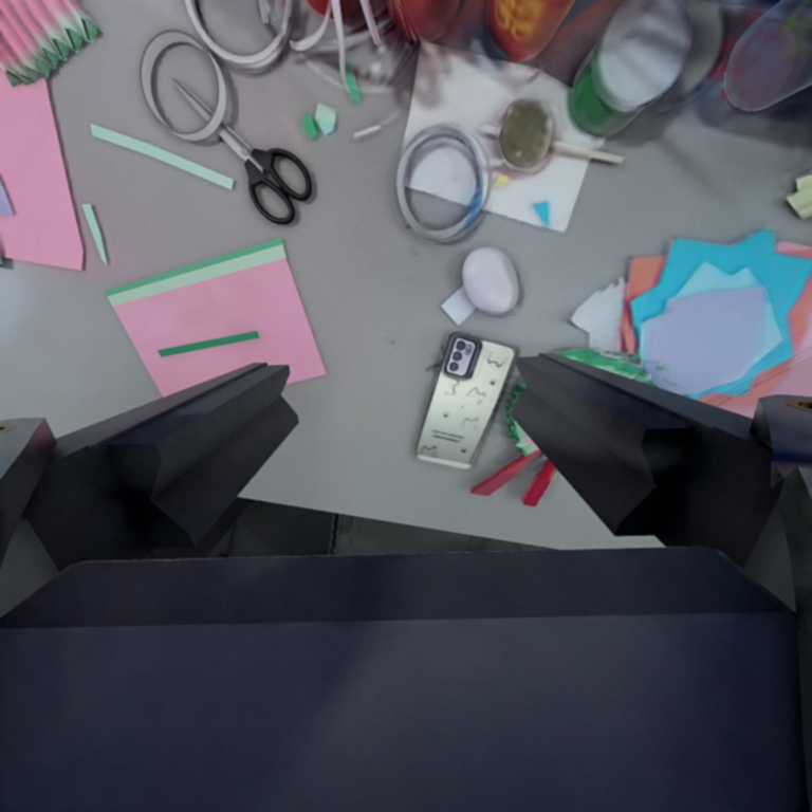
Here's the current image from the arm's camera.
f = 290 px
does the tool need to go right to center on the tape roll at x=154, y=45 No
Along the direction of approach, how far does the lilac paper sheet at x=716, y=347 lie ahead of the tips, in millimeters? 213 millimeters
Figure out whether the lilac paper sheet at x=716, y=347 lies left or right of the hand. Right
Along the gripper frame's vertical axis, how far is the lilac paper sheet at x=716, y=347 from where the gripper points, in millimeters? Down by 22 millimeters
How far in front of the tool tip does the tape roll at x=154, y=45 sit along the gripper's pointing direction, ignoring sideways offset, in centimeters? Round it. 24 centimeters
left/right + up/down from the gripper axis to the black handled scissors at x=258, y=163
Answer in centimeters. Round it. Left by 14 centimeters, up by 15 centimeters
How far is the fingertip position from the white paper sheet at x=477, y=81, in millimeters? 319 millimeters
